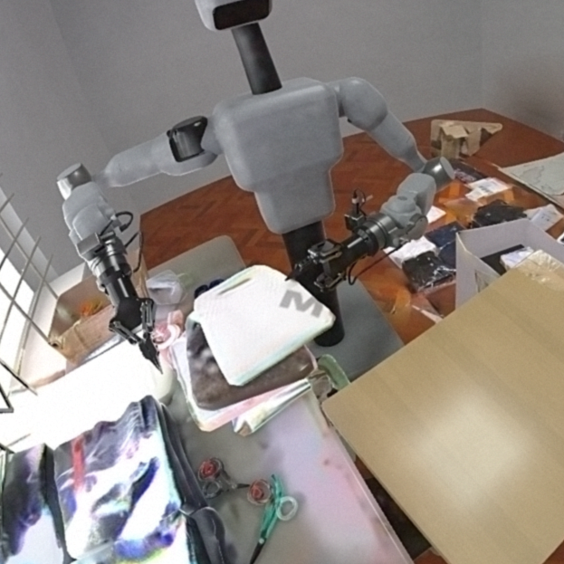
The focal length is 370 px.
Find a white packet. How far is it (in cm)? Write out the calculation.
Pixel: (264, 325)
Endpoints: (210, 347), (302, 286)
Apparent size = √((302 − 210)² + (347 − 286)²) = 110 px
Physical size ≈ 19.5 cm
Depth = focal length × physical size / apparent size = 370 × 19.5 / 110 = 65.6 cm
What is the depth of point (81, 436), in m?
0.60
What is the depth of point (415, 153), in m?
0.93
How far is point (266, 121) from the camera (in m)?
0.71
